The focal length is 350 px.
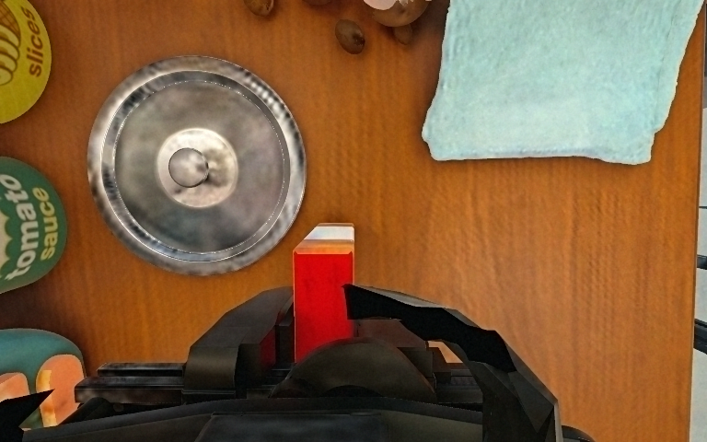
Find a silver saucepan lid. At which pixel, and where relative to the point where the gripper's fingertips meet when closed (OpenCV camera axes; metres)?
[180,128], offset (-0.071, -0.077, 0.039)

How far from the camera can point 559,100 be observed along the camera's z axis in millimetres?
154

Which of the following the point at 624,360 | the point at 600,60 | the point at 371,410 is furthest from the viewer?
the point at 624,360

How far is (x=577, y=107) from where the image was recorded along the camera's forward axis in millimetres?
154

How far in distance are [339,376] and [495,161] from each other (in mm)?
135

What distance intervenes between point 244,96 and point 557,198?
0.510 ft

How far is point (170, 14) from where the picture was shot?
0.522 ft

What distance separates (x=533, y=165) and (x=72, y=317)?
23.6 cm

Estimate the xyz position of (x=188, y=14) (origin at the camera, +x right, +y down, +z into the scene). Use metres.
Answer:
(-0.075, -0.094, 0.159)

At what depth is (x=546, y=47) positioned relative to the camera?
0.480ft

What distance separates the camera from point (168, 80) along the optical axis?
160mm

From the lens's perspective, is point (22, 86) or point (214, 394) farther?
point (22, 86)

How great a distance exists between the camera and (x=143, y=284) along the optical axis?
0.560 feet

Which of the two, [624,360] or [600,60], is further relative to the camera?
[624,360]

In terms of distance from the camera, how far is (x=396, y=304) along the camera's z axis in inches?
0.75

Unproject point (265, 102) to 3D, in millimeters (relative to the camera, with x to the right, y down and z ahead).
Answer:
(-40, -54, 159)

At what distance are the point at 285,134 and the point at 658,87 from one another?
16.6cm

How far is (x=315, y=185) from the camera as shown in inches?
6.55
